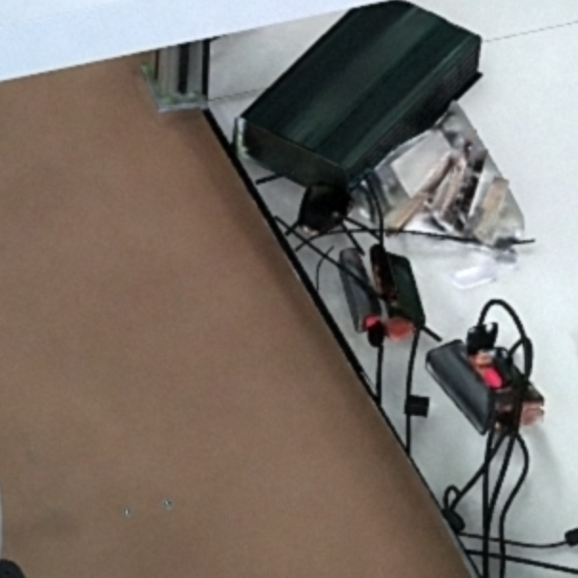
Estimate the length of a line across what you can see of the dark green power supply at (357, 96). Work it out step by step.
Real span ≈ 12.9 cm
Edges: (309, 47), (402, 143)
Span in pixels = sqrt((402 - 309)^2 + (143 - 47)^2) = 134 px
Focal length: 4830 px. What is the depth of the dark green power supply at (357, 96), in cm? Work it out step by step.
Distance = focal length * real span / span in pixels = 4830 * 12.9 / 134 = 465.0 cm
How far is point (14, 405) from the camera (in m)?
4.142
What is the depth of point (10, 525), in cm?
403.3
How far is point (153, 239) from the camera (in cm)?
431.7
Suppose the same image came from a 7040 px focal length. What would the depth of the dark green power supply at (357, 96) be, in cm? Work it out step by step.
Distance = focal length * real span / span in pixels = 7040 * 12.9 / 134 = 677.7 cm
